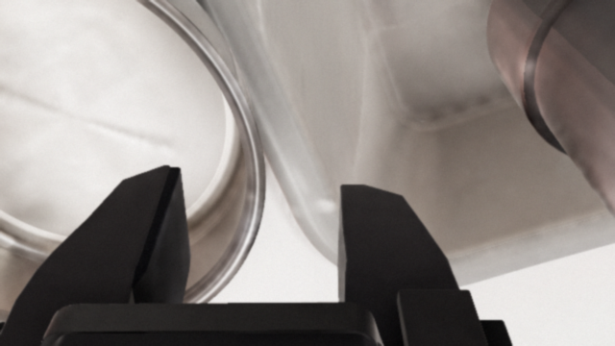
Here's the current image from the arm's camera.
[request] What's the distance to point (341, 145) from the camera position?
[reply] 188 mm
[request] Where along the depth axis is point (555, 345), counting from the camera?
[reply] 207 mm
[request] How far is point (271, 235) from where the picture was taken?
[reply] 187 mm
[request] For this image, determine the depth of point (341, 341).
[reply] 52 mm
[request] Given 100 mm, is point (553, 343) nearer the camera than that?
[reply] No
[request] point (105, 217) vs point (569, 279), which is further away
[reply] Point (569, 279)
